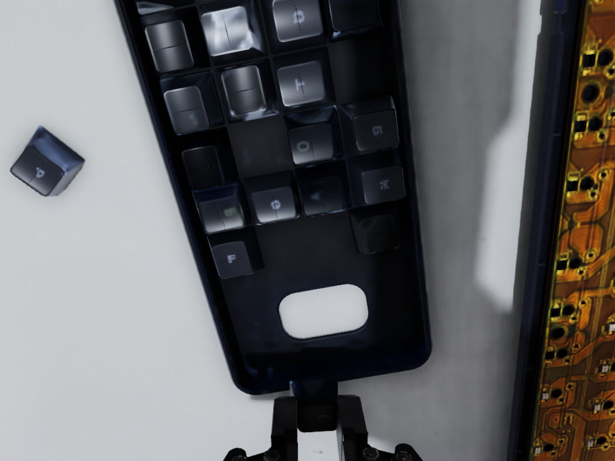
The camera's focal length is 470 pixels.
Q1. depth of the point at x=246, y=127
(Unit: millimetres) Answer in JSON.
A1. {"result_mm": 159}

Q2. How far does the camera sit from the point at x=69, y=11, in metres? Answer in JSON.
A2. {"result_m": 0.146}

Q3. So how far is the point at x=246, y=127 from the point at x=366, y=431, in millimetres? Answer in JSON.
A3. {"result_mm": 108}

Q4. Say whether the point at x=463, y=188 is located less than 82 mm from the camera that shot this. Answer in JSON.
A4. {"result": false}

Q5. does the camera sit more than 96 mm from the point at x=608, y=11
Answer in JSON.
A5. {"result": true}

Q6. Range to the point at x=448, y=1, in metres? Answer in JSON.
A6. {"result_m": 0.148}

